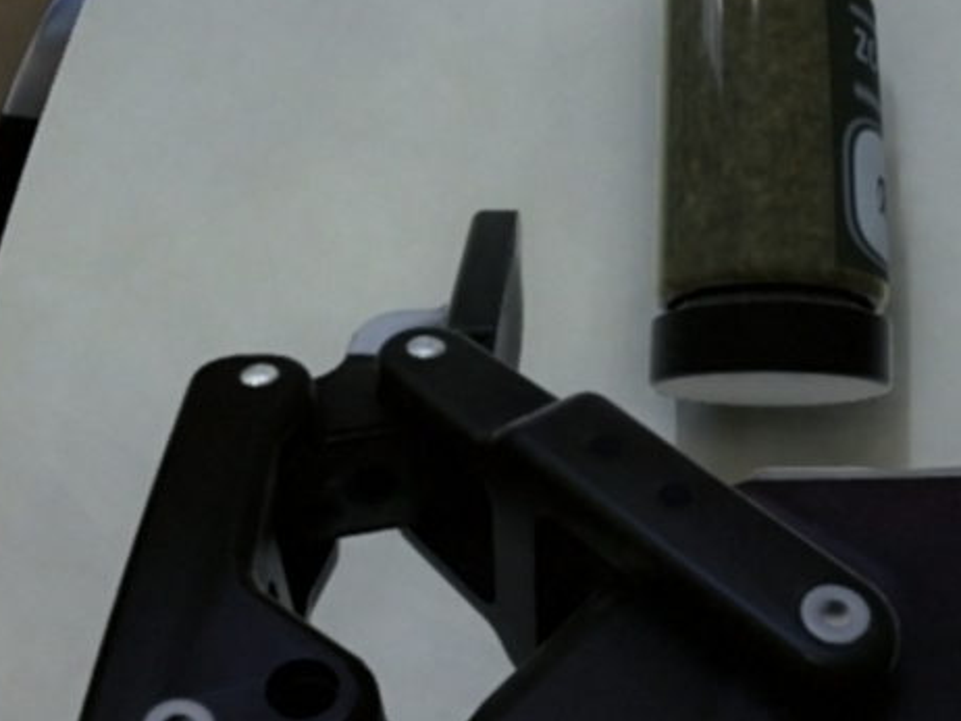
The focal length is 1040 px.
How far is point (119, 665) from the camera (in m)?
0.072
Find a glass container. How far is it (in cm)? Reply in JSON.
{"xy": [745, 192], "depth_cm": 17.4}
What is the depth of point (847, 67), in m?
0.182
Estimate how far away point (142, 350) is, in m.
0.207
